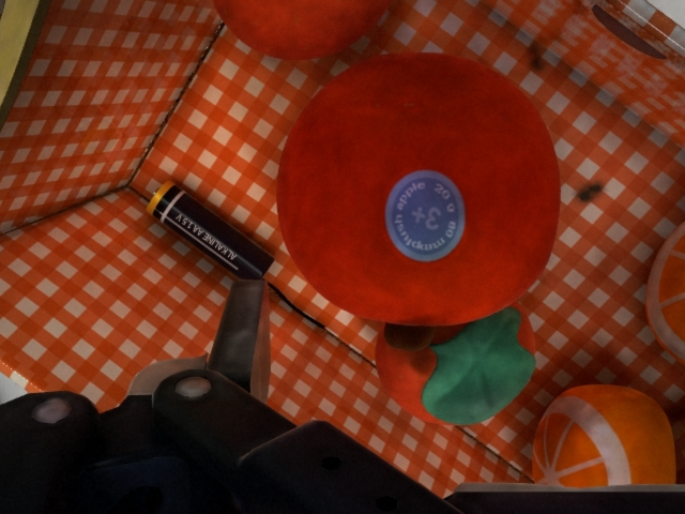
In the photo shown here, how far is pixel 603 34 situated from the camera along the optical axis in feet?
0.710

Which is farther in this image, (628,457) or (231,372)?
(628,457)

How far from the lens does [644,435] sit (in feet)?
0.834

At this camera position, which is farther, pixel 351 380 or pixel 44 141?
pixel 351 380

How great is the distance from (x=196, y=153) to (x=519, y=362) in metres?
0.137

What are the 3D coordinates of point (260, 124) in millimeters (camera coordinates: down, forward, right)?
(-47, 294, -29)

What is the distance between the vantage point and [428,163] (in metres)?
0.215

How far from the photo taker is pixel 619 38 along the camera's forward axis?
20.1cm

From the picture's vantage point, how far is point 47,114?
239mm

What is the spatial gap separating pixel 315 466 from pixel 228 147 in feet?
0.720

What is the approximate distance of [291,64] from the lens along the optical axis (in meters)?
0.284

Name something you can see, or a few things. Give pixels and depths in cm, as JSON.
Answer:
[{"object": "battery", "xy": [163, 199], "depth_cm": 29.7}, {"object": "big red apple plush", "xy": [410, 228], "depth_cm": 21.6}]

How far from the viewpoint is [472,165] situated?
0.709ft

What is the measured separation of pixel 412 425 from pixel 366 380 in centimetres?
2.4

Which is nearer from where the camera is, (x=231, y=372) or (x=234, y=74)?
(x=231, y=372)

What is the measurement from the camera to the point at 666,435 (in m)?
0.260

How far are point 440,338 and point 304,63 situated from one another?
105 millimetres

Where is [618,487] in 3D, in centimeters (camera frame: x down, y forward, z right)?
(2.8, 10.3, 3.4)
